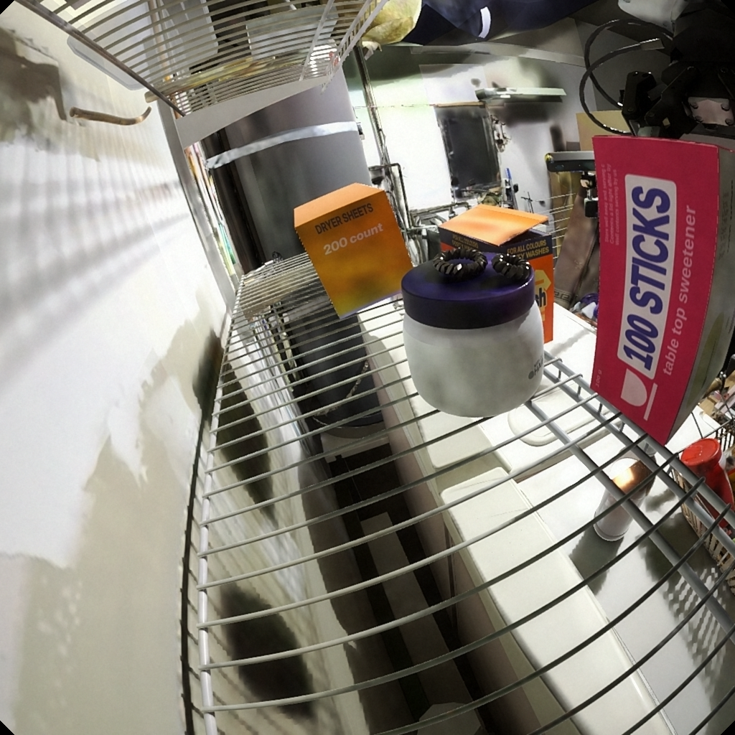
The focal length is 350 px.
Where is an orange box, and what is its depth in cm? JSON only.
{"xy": [364, 245], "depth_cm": 36.6}
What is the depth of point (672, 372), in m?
0.117
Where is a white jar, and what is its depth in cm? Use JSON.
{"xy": [512, 370], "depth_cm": 20.0}
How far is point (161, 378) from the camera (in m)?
0.289
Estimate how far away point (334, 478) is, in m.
0.213
